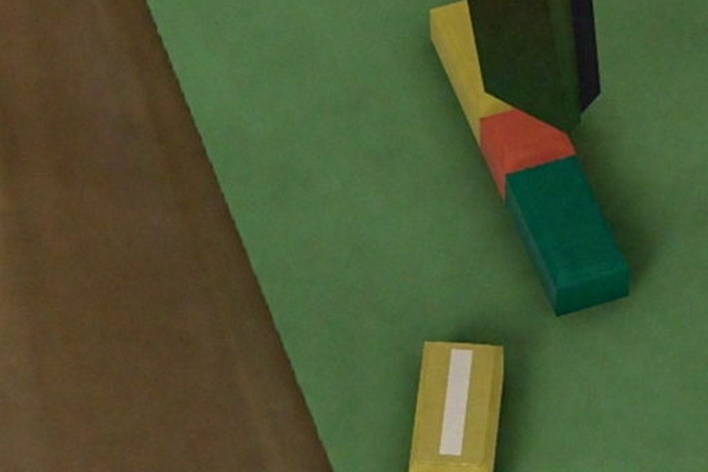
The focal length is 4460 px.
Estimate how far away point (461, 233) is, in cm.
93.3
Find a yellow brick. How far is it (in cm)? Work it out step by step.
Location: (451, 375)
Edge pixels: (416, 404), (498, 413)
Size in the image = √((498 - 416)² + (413 - 404)²) = 82 px
Real size ≈ 1.7 cm
Depth = focal length × real size / size in the image = 4460 × 1.7 / 82 = 92.5 cm
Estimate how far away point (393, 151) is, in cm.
94.6
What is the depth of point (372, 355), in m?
0.91
